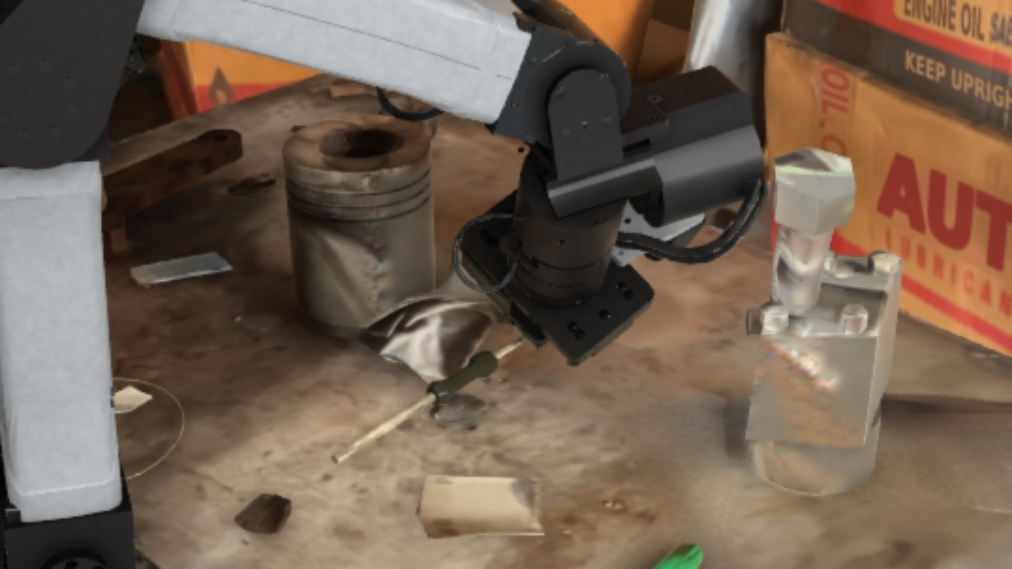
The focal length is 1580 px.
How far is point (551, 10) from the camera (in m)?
0.781
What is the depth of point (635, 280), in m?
0.900
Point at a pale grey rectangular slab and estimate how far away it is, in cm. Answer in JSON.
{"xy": [143, 276], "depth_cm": 130.6}
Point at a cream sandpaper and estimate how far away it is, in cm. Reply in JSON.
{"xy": [489, 507], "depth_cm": 104.8}
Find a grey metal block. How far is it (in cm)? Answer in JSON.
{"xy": [855, 316], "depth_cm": 98.3}
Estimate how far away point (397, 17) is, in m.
0.716
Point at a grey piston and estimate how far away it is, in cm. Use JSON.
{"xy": [365, 171], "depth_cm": 116.9}
